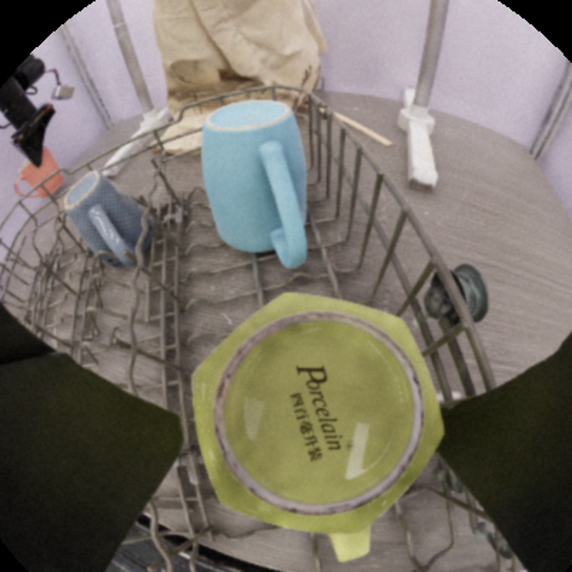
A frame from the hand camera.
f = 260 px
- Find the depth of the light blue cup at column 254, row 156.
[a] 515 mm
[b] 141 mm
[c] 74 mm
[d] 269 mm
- b
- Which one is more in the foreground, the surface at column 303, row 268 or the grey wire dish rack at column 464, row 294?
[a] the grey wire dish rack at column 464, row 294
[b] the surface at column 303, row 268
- a
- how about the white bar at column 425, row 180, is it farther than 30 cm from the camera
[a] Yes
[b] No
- b
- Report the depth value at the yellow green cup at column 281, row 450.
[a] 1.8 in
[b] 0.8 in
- a
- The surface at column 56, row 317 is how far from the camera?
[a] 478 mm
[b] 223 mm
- b
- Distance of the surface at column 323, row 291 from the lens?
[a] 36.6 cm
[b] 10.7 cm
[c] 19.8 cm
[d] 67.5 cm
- c
